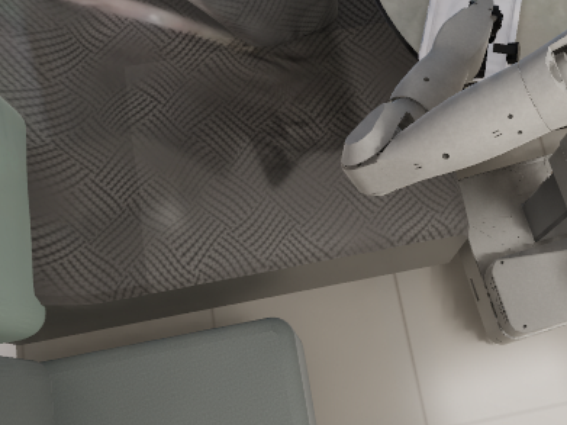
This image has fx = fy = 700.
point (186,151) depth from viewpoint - 1.94 m
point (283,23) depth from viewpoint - 1.93 m
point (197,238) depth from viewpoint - 1.88 m
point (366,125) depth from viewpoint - 1.16 m
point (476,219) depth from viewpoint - 2.04 m
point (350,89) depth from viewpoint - 1.95 m
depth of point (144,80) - 2.00 m
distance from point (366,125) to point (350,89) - 0.82 m
